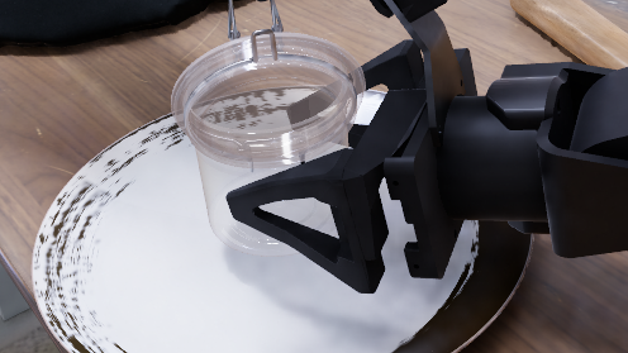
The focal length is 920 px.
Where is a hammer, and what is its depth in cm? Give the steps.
Position in the image: (575, 32)
Opposite edges: (566, 49), (594, 10)
Span in the image = √((594 − 566)² + (49 − 10)²) = 48 px
Real span ≈ 3.4 cm
Depth = focal length × real span ÷ span in the image = 920 × 3.4 ÷ 48 = 65.2 cm
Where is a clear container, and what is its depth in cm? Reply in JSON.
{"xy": [266, 119], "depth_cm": 36.6}
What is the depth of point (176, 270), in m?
0.49
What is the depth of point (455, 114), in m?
0.41
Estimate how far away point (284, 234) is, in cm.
42.9
